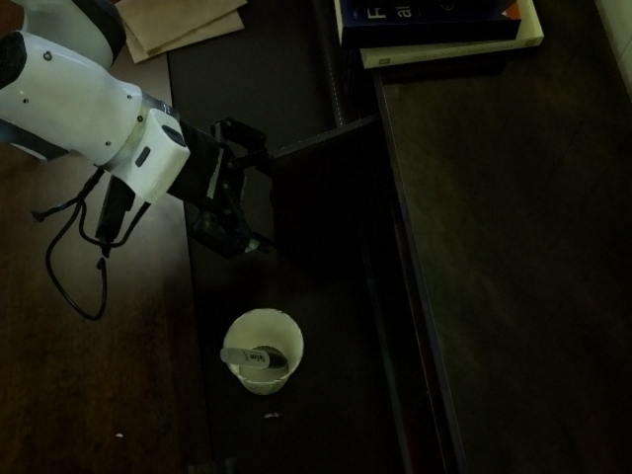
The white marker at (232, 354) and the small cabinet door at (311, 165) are 22.7cm apart.
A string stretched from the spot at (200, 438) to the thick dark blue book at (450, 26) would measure 55.1cm.
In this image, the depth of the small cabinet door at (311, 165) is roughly 99.3cm.
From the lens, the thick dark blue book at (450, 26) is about 93.0cm away.
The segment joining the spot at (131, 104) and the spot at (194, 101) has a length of 39.4cm.
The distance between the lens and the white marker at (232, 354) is 96.0cm.
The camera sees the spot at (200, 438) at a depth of 104.7cm.
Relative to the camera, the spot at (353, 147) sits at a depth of 99.8cm.
